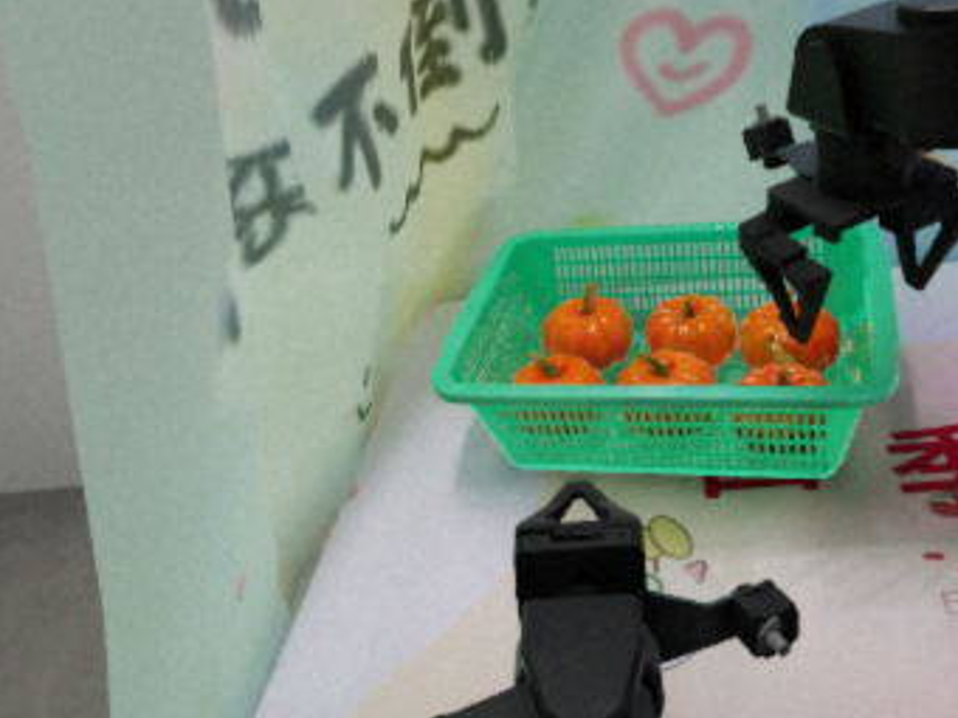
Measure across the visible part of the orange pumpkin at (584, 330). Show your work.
Physical size: about 8.0 cm
Edges: (558, 304), (616, 362)
Size in the image = sqrt((616 - 558)^2 + (362 - 304)^2) = 82 px
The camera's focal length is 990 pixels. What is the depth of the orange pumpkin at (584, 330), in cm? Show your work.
Distance from the camera = focal length * physical size / size in the image = 990 * 8.0 / 82 = 96.6 cm
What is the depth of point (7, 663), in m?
1.756
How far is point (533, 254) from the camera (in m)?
0.975
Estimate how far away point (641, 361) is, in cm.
84.1
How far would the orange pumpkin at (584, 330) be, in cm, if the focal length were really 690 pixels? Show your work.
Distance from the camera = focal length * physical size / size in the image = 690 * 8.0 / 82 = 67.3 cm
